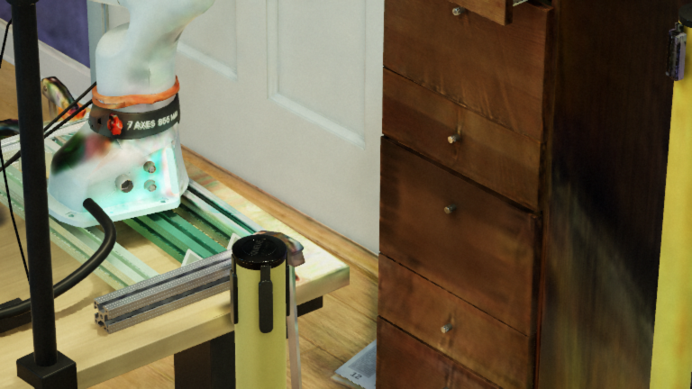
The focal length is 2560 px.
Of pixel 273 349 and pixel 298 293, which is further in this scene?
pixel 298 293

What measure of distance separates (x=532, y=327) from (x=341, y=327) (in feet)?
2.66

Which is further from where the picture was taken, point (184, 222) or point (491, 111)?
point (491, 111)

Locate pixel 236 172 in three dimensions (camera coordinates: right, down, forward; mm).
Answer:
(-225, -45, 5273)

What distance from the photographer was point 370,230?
4997 mm

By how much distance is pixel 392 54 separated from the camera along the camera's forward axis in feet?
13.41

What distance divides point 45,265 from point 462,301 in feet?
3.61

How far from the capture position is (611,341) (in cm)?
421.3

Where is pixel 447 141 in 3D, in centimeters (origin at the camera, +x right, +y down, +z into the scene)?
(16.0, -8.3, 405.8)

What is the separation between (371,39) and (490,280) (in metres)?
0.84

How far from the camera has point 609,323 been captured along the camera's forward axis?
13.743 ft

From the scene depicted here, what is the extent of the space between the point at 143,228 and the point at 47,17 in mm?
2052

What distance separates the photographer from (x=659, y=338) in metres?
3.90

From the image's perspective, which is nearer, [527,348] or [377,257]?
[527,348]

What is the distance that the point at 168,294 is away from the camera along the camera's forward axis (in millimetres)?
3449

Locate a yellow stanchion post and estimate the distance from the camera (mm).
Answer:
[265, 330], 3092 mm

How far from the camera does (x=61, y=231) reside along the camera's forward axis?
359.9cm

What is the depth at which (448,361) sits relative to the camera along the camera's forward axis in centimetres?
424.6
